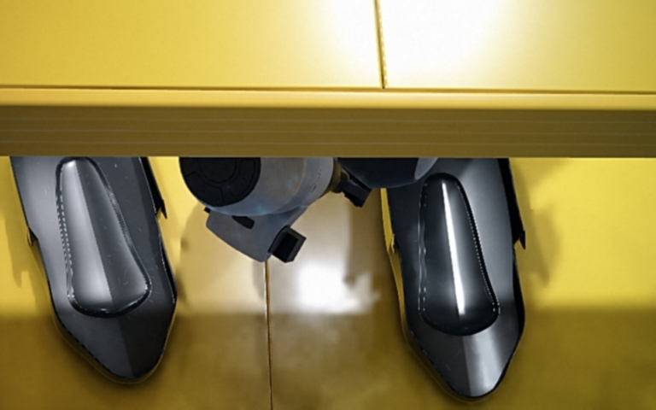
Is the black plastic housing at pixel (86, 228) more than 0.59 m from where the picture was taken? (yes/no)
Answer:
yes
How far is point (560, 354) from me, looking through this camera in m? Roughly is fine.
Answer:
approximately 1.5 m
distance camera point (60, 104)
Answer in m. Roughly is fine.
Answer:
approximately 0.7 m
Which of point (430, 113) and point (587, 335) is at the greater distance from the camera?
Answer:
point (587, 335)
